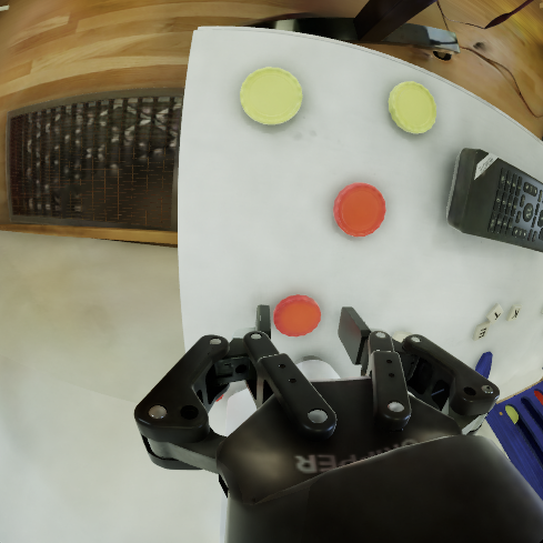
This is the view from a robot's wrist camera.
The black remote control located at (476, 184) has a depth from the camera of 0.119 meters.
The camera sees the red token located at (294, 311) at a depth of 0.174 meters.
Relative to the spot at (439, 350), the spot at (289, 295) is further back by 0.067 meters.
The z-distance from the camera to the yellow token located at (418, 111) is 0.118 meters.
Seen from the camera, of the spot at (418, 374) and the spot at (301, 262) the further one is the spot at (301, 262).
Of the spot at (371, 295) and the spot at (42, 140), the one in front from the camera's view is the spot at (371, 295).
